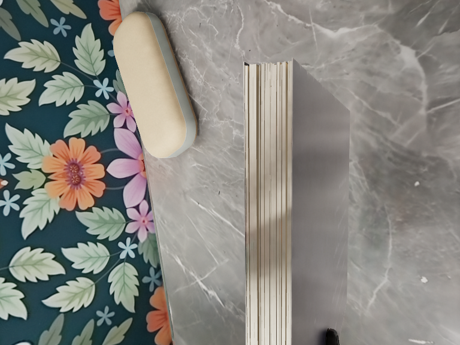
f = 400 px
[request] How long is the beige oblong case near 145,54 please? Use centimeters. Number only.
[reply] 17.7
